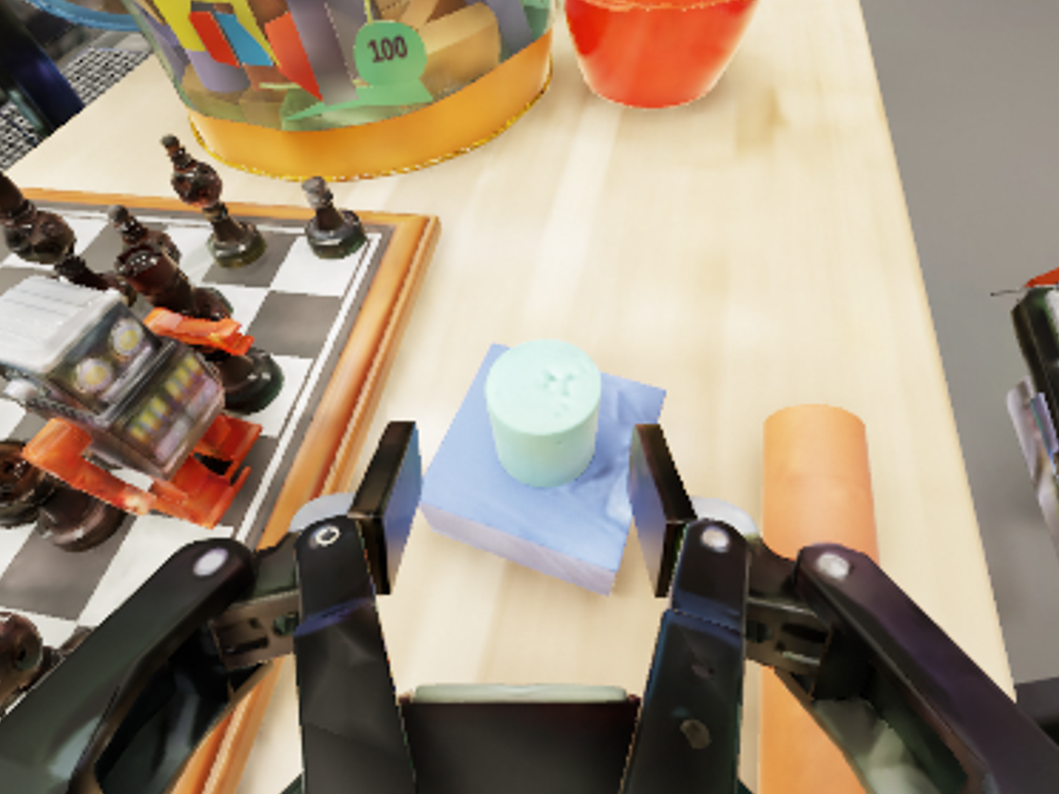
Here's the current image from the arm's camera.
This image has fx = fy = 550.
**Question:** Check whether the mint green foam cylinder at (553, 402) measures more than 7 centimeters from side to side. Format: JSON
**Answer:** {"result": false}

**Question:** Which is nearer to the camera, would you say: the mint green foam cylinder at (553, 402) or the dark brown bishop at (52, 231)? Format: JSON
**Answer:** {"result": "mint green foam cylinder"}

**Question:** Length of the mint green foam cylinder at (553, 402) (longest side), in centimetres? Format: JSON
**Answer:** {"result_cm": 5.1}

